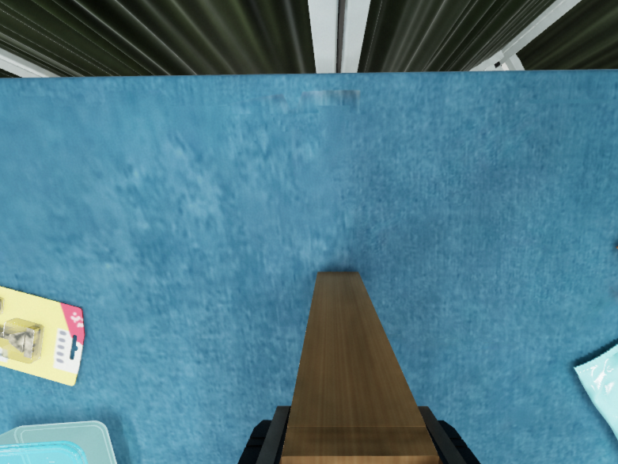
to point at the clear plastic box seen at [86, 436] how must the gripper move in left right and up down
To point right at the clear plastic box seen at [86, 436], I need to shift 0.288 m left and 0.135 m down.
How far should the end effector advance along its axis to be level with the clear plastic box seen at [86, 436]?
Only counting the approach direction, the clear plastic box seen at [86, 436] is forward of the fingertip plane by 0.210 m.
